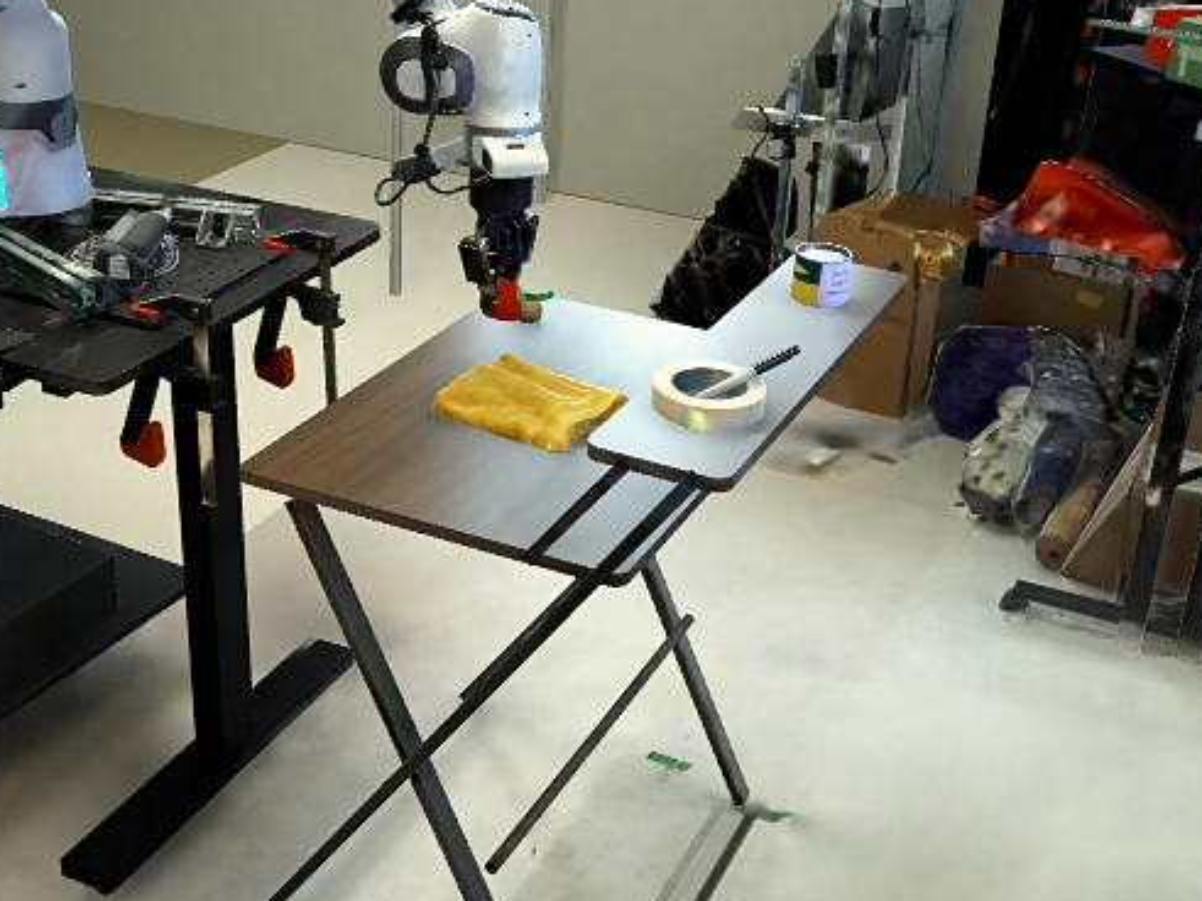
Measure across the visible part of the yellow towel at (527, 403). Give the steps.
True size: about 16.8 cm
Edges: (455, 379), (594, 426)
Apparent size = sqrt((594 - 455)^2 + (426 - 379)^2) = 147 px
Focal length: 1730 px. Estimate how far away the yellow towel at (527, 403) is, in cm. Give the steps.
Distance = focal length * true size / apparent size = 1730 * 16.8 / 147 = 197.7 cm
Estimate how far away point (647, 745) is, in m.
2.590
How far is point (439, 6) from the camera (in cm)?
200.9
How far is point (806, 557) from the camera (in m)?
3.125
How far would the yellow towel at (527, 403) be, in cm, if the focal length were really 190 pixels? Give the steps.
Distance = focal length * true size / apparent size = 190 * 16.8 / 147 = 21.7 cm
